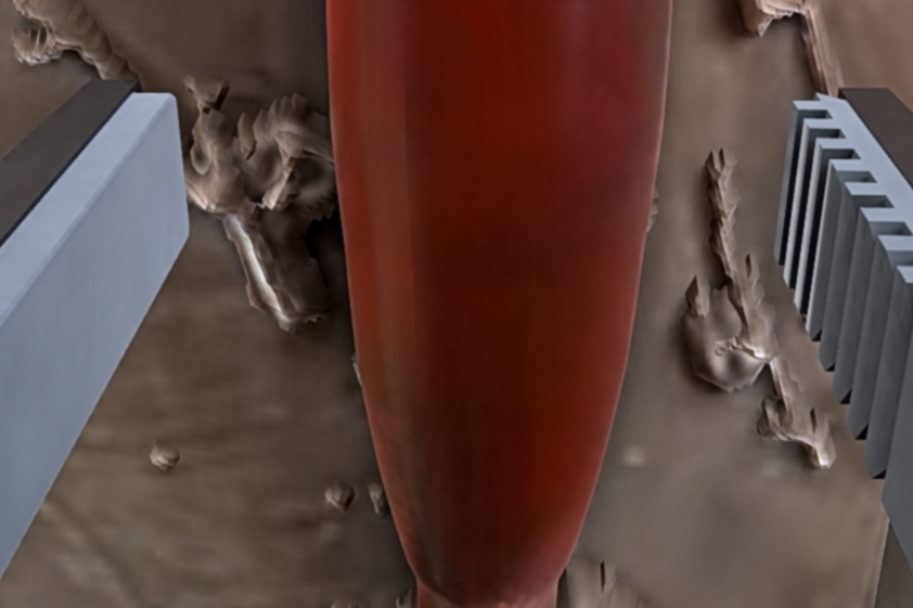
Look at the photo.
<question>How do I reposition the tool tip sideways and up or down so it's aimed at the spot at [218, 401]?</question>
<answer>left: 1.2 inches, down: 1.5 inches</answer>
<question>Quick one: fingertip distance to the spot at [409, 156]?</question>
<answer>0.5 inches</answer>
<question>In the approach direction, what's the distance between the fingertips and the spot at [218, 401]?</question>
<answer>1.2 inches</answer>
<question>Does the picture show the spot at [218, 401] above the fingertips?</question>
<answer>no</answer>
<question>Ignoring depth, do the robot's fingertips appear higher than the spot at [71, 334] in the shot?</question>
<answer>yes</answer>
